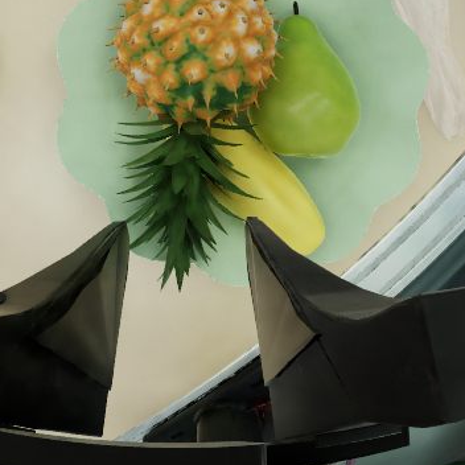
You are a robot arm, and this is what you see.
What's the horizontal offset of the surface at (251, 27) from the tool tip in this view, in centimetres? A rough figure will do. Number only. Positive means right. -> 3
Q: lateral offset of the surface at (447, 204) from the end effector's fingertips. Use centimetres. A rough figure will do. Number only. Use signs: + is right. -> 23
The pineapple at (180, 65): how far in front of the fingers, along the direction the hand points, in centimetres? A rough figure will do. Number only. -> 8
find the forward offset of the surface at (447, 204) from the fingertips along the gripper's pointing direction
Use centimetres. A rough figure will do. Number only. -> 9
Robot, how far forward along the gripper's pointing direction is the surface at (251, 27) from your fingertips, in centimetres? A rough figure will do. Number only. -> 9
